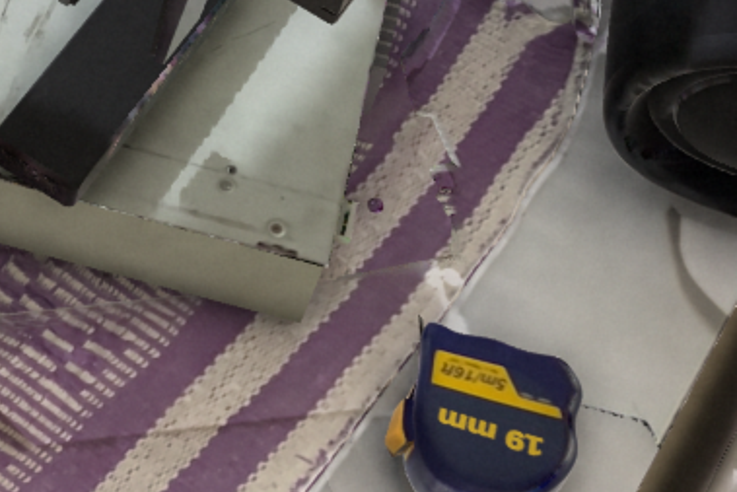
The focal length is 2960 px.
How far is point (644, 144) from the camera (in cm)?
112.0
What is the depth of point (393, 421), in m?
1.073
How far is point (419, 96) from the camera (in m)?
1.161
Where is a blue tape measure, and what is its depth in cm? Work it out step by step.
Location: (491, 430)
Endpoints: (399, 405), (577, 458)
Apparent size = sqrt((577 - 399)**2 + (458 - 405)**2) = 186 px
Real size ~ 6.6 cm
Distance from the camera = focal length * real size / apparent size = 2960 * 6.6 / 186 = 105.0 cm
